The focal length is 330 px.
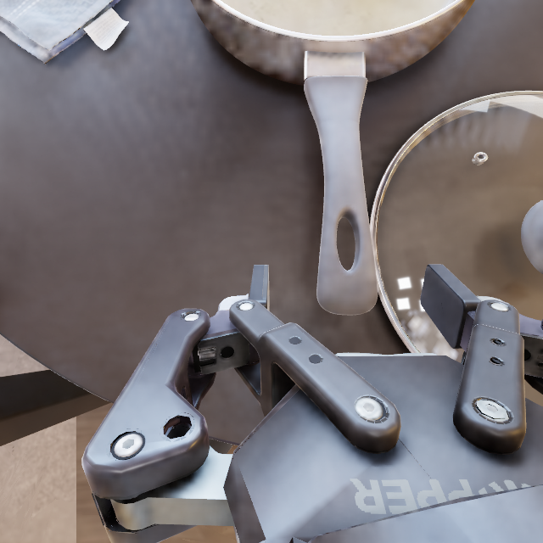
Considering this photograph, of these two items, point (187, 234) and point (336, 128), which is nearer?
point (336, 128)

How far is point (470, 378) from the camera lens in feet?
0.250

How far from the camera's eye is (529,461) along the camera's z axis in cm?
6.4

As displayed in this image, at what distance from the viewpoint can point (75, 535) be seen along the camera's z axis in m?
0.910

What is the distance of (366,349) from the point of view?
256 mm

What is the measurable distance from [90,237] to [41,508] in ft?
3.480

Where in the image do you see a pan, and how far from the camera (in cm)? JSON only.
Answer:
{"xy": [337, 41], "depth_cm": 23.0}

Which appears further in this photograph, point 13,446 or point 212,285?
point 13,446

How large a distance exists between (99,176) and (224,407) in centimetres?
22.3

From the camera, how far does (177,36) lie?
31.8cm

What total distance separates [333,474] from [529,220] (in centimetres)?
25.3

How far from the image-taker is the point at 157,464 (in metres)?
0.065

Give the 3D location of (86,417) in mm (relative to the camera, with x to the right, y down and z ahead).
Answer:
(-536, 425, 966)

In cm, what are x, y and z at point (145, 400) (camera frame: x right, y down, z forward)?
(-2.9, 3.0, 7.7)

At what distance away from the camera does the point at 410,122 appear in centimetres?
29.1

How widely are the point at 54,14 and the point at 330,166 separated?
327 mm

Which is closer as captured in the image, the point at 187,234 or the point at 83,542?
the point at 187,234

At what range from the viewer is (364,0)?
311 mm
